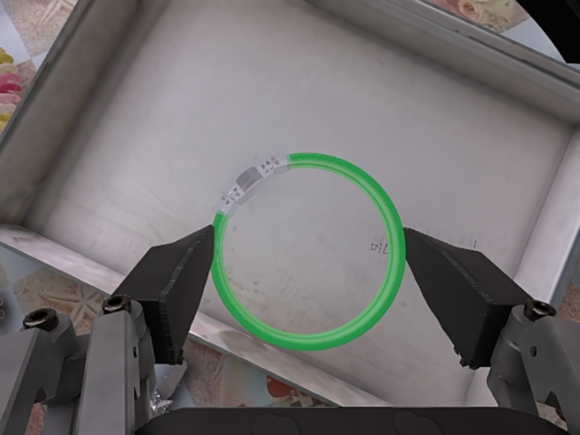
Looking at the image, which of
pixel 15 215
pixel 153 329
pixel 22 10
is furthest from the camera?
pixel 22 10

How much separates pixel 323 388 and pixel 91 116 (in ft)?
0.702

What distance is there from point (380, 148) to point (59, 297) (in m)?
0.220

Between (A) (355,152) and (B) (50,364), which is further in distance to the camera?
(A) (355,152)

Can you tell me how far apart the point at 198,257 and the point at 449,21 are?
18.7 centimetres

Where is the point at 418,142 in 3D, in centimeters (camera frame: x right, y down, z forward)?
(8.2, -4.8, 20.0)

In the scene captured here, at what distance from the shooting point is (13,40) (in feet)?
0.681

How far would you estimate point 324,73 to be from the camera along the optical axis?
0.204 m

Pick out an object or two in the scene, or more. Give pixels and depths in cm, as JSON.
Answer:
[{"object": "green bangle", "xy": [236, 195], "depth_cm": 12.4}]

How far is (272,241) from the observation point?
193 mm

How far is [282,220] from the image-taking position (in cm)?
19.4

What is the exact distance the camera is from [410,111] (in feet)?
0.663

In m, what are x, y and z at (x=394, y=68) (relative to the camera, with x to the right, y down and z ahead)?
(0.069, -0.098, 0.205)

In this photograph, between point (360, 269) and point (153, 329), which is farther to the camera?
point (360, 269)

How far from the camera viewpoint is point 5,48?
0.678 feet

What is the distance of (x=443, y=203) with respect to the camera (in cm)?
19.6

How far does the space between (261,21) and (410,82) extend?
0.107m

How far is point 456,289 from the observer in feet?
0.286
